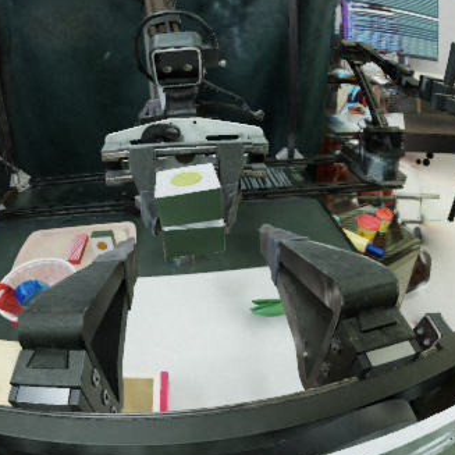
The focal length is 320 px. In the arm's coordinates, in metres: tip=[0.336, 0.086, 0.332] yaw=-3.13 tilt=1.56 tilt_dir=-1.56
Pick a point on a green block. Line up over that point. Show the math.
Green block: at (206, 238)
Where the gripper would land: (206, 422)
Gap right in the picture: about 0.007 m
Gap up in the picture: about 0.030 m
Picture right, in the arm's axes = (cos(yaw), sin(yaw)) = (cos(-3.13), sin(-3.13)) = (-1.000, -0.012)
Picture up, in the arm's axes = (-sin(yaw), cos(yaw)) = (0.012, -1.000)
Move = gap right * picture right + gap up * picture up = 0.007 * (-1.000, -0.012) + 0.030 * (0.012, -1.000) = (-0.007, -0.030) m
New position = tip + move = (0.336, 0.086) + (-0.007, -0.030) = (0.329, 0.056) m
Length of the move = sqrt((-0.007)^2 + (-0.030)^2) = 0.031 m
Already lined up (within 0.02 m)? 0.031 >= 0.02, so no
